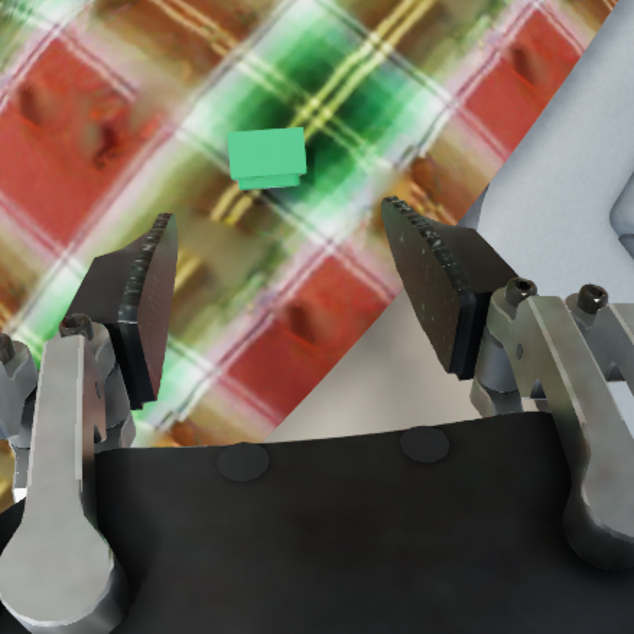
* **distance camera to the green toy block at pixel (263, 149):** 18cm
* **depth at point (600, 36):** 48cm
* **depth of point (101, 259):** 10cm
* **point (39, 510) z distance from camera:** 4cm
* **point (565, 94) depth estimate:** 49cm
